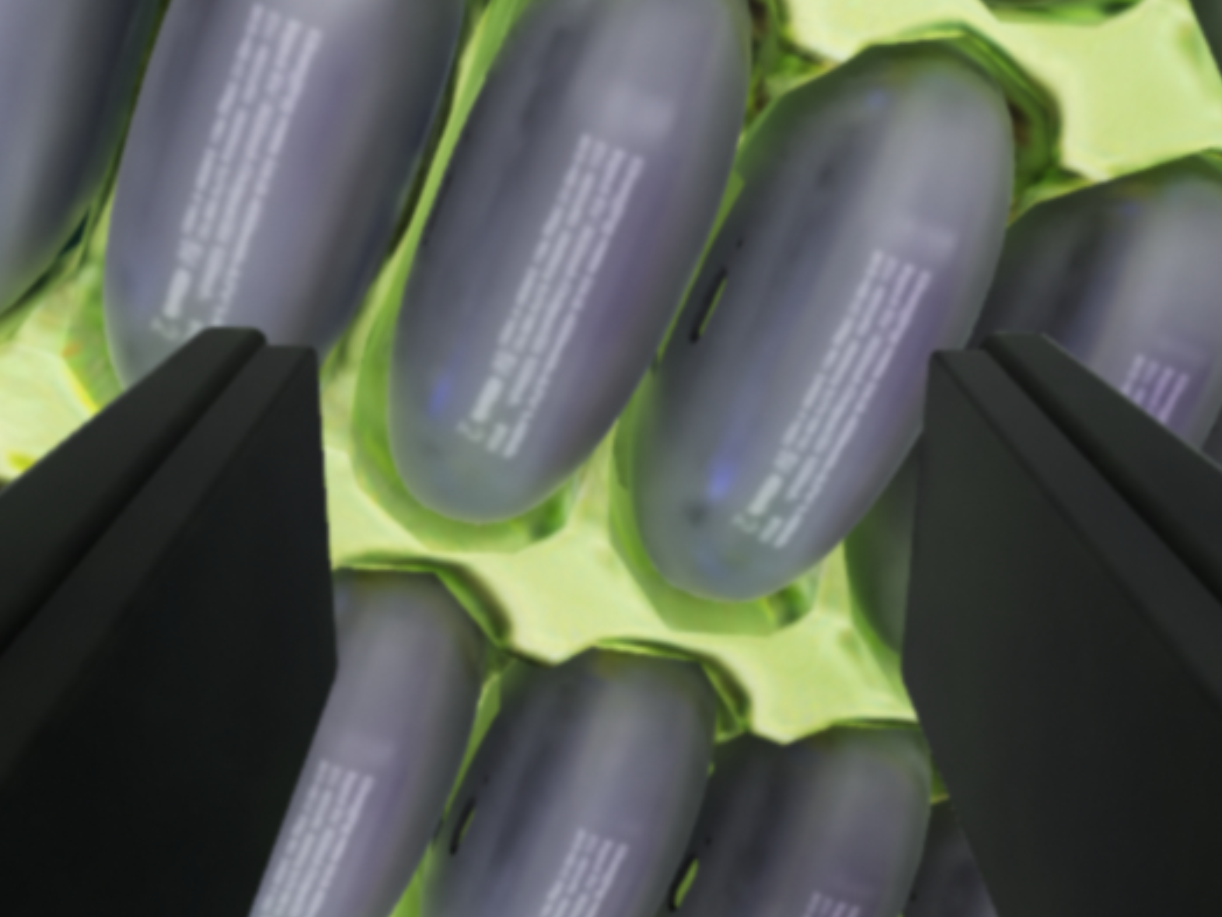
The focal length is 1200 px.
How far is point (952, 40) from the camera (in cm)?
12.8
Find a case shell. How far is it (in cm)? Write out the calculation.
Position in the image: (537, 348)
Edge pixels: (443, 171), (694, 272)
Apparent size = sqrt((694 - 443)^2 + (272 - 171)^2) = 271 px
True size ≈ 2.8 cm
Depth = focal length * true size / apparent size = 1200 * 2.8 / 271 = 12.4 cm
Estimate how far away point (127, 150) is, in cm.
11.4
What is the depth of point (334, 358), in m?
0.14
